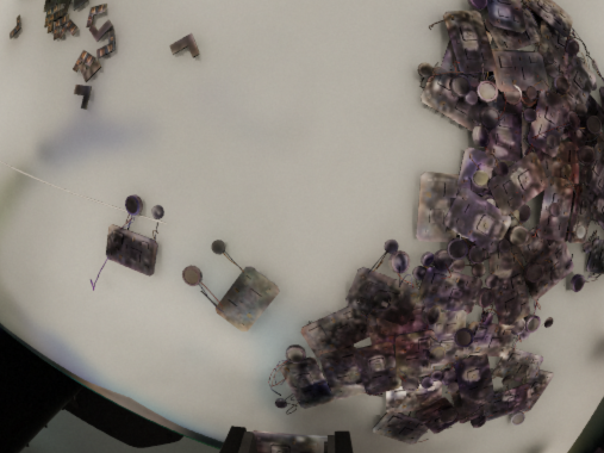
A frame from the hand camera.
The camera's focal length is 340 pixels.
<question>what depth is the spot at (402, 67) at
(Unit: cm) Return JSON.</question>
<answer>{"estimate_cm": 10.6}</answer>
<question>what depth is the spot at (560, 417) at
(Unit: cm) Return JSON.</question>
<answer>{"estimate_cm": 12.8}</answer>
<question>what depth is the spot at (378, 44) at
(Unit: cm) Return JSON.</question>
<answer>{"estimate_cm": 10.6}</answer>
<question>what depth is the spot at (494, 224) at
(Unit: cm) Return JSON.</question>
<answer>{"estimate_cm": 10.7}</answer>
